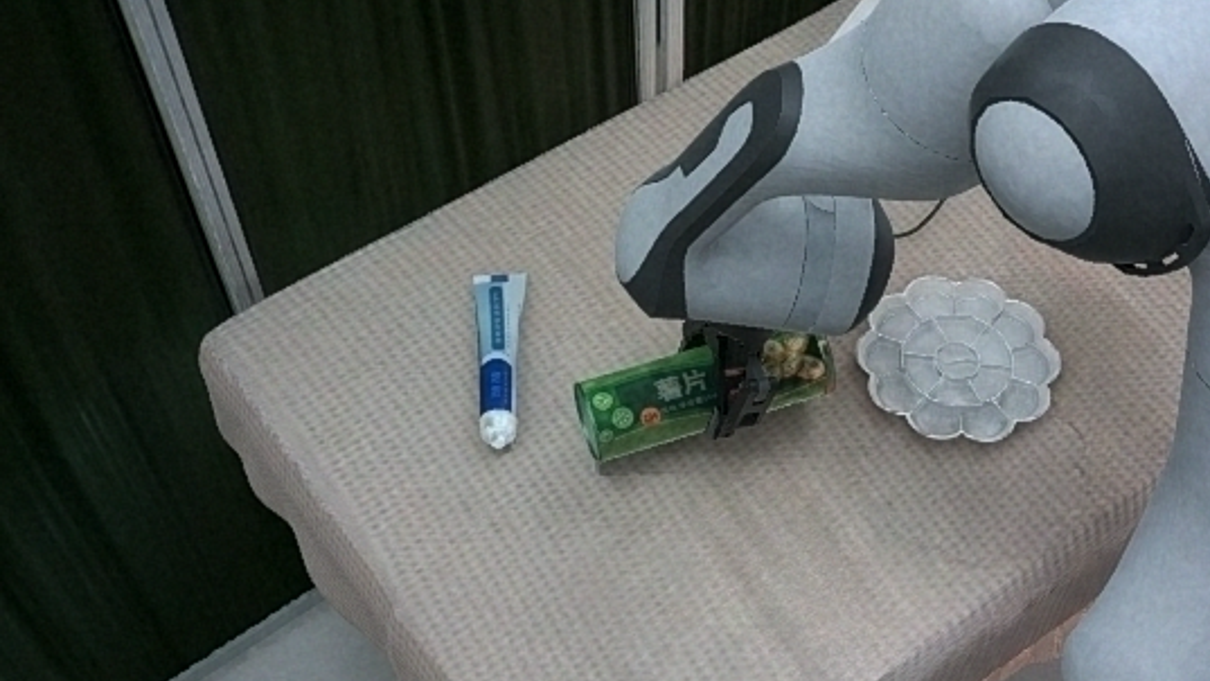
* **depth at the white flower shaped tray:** 1.4 meters.
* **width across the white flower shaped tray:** 0.2 meters.
